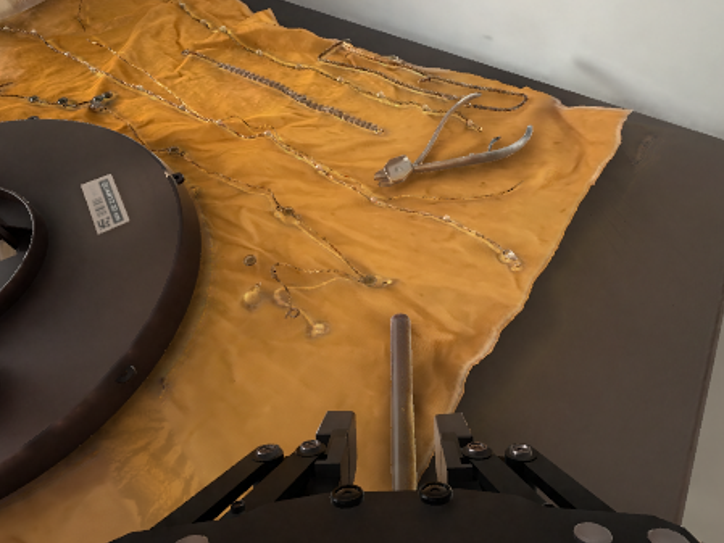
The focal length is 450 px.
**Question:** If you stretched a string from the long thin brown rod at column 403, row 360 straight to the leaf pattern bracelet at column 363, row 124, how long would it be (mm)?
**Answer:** 157 millimetres

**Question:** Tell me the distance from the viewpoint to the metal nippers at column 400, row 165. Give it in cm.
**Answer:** 24.1 centimetres

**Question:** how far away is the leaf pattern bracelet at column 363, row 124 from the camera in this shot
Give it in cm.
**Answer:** 27.3 centimetres

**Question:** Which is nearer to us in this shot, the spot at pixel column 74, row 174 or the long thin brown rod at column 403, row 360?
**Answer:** the long thin brown rod at column 403, row 360

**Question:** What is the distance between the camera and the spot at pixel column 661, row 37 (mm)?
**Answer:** 254 millimetres

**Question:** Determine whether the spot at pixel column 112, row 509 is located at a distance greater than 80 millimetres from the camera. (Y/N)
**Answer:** Y

